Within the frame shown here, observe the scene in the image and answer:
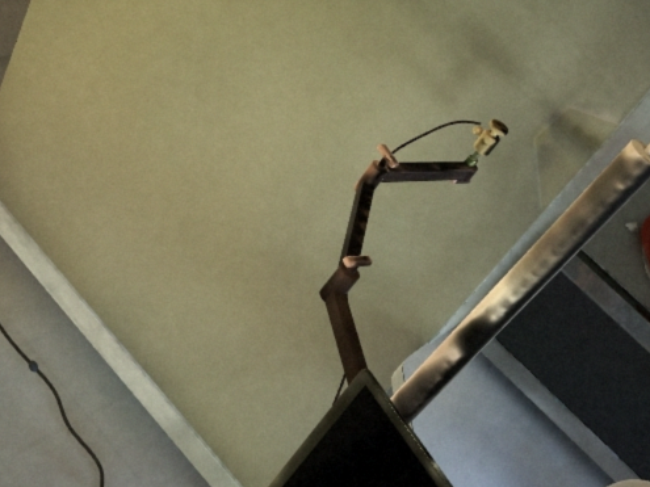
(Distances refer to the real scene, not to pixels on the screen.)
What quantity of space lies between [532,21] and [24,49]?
4.034 feet

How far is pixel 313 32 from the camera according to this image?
1702 mm

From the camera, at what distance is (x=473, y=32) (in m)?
1.523

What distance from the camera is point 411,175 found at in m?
1.320

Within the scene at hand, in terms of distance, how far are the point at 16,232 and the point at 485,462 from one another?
1.342 metres

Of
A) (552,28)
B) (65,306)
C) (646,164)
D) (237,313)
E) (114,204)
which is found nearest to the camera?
(646,164)

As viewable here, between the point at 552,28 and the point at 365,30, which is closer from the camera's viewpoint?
the point at 552,28

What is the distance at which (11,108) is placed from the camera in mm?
2263

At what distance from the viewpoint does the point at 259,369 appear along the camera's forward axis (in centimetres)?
201.5

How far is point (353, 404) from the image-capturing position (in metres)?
0.840

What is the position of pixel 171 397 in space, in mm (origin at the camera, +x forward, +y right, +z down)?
(2209, -353, 353)

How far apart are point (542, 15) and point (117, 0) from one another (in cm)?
92.3

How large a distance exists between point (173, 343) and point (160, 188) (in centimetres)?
35.8

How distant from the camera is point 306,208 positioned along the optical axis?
5.974 ft

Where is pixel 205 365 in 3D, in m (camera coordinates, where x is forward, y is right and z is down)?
(2.111, -0.262, 0.268)

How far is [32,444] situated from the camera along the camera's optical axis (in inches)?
80.86

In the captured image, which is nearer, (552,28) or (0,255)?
(552,28)

